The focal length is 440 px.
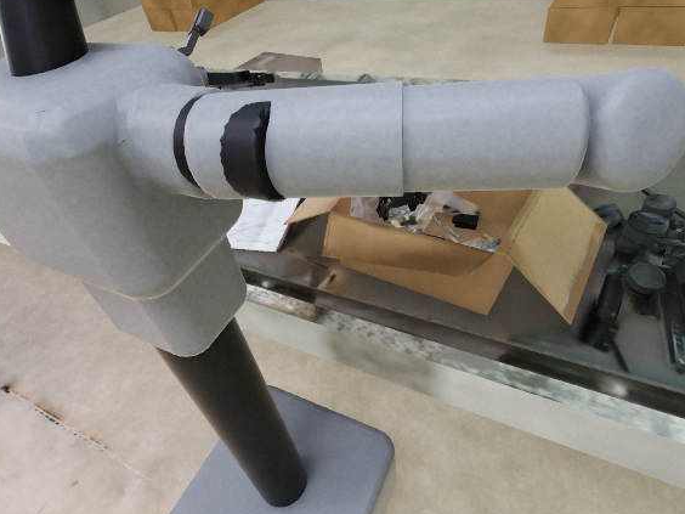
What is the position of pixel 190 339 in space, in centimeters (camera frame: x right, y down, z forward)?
(-20.2, 10.9, 57.5)

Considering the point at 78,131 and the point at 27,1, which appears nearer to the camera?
the point at 78,131

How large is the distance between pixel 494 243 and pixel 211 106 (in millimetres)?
610

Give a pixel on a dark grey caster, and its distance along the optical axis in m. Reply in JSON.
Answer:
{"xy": [668, 252], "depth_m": 0.686}

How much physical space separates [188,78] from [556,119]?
1.093ft

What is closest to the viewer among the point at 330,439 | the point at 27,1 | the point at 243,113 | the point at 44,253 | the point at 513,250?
the point at 243,113

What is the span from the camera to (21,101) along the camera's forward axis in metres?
0.353

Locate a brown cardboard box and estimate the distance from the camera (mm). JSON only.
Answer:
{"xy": [538, 247], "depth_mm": 660}

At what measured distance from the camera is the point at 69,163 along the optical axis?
0.348 meters

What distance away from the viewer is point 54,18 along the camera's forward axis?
1.295 feet

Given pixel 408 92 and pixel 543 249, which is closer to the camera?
pixel 408 92

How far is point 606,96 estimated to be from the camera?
0.302 m

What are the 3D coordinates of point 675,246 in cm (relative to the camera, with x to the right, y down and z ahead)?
(51.7, -1.7, 68.3)

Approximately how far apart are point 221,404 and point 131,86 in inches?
21.37

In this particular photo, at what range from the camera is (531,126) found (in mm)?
302

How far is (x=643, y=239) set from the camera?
73.9 centimetres

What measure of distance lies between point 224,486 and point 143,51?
3.599 feet

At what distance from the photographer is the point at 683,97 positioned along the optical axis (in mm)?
303

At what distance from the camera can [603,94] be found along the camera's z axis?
30.5 centimetres
